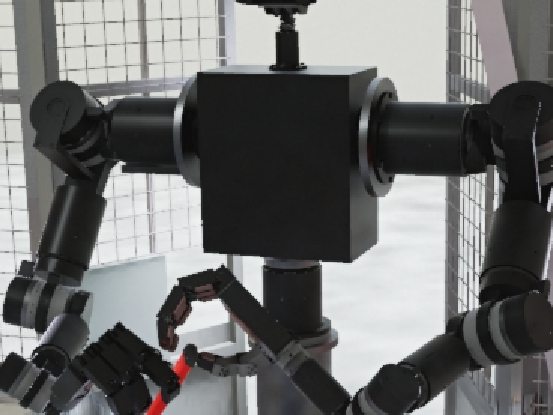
The depth of point 510,36 is 2.36 m.
Along the camera's viewing axis, point 230,217 is 2.23 m out.
The Euclidean distance from point 230,217 to point 510,36 measures 0.66 m.
From the viewpoint of this photo, point 335,128 is 2.12 m away.
From the viewpoint of this photo, point 194,293 is 1.85 m away.
The z-distance from the camera to point 18,296 is 2.32 m.
The camera's distance to point 60,367 comes out to 2.15 m.
